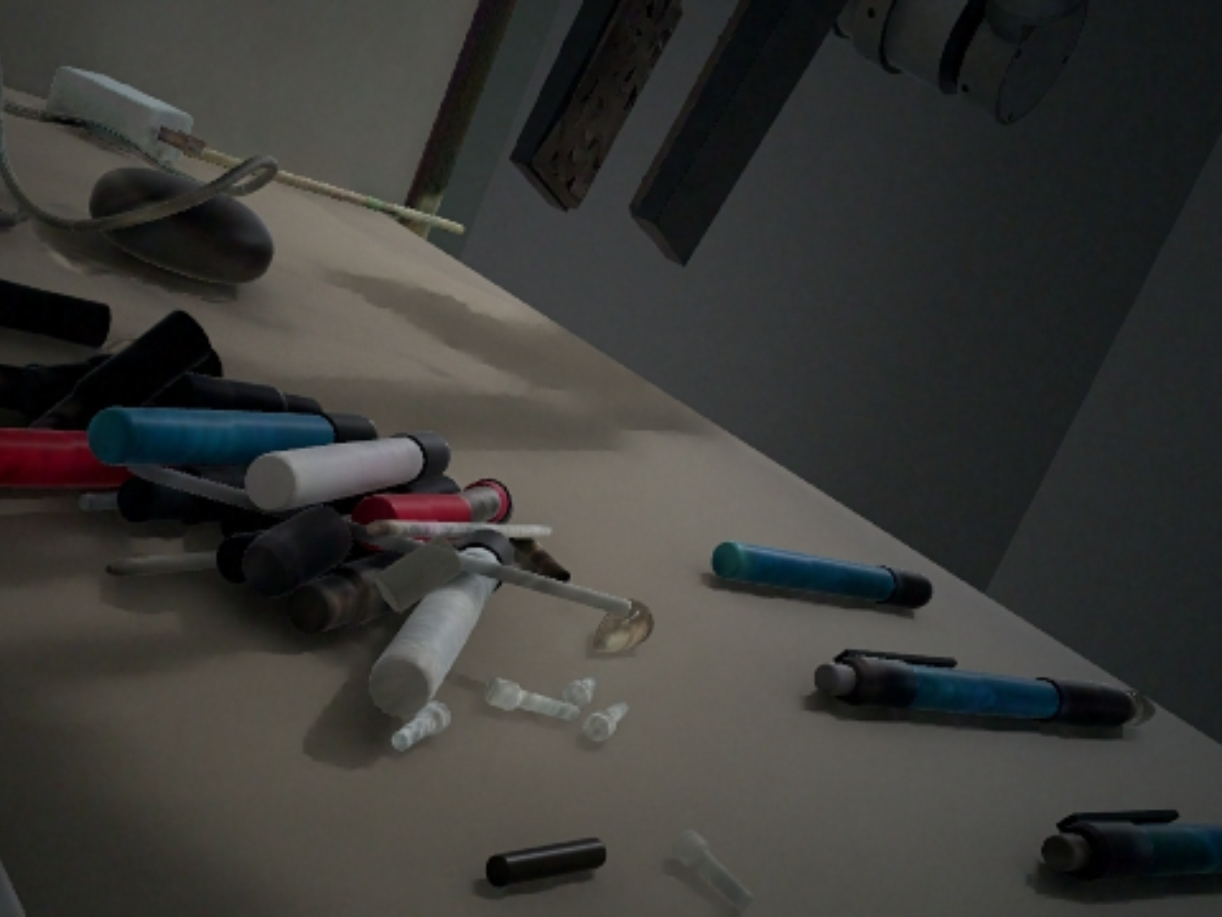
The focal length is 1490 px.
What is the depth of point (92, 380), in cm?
27.7
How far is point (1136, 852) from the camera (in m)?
0.283
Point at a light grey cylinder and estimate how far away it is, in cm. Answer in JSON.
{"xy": [403, 678], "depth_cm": 22.0}
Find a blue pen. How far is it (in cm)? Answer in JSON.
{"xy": [892, 686], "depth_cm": 32.6}
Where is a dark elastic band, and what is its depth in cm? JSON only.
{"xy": [1, 217], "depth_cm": 42.8}
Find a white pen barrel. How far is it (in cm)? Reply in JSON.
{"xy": [413, 457], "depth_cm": 30.4}
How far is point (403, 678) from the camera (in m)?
0.220
